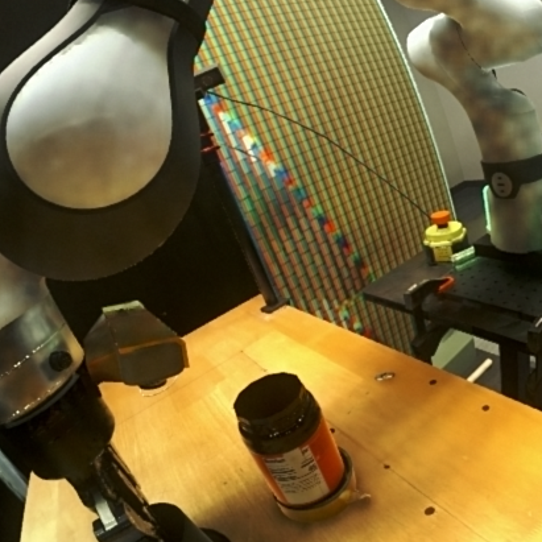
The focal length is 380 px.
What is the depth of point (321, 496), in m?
0.298
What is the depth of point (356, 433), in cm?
39.1
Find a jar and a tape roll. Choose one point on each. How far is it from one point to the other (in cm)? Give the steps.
Jar: at (278, 433), depth ≈ 27.4 cm
Tape roll: at (327, 513), depth ≈ 29.9 cm
Gap in the image plane ≈ 10.0 cm
Depth gap = 29.9 - 27.4 = 2.5 cm
Distance = sqrt(gap in the image plane^2 + depth gap^2) = sqrt(10.0^2 + 2.5^2) = 10.3 cm
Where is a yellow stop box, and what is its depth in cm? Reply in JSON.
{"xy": [447, 234], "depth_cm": 66.3}
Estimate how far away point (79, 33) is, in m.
0.111
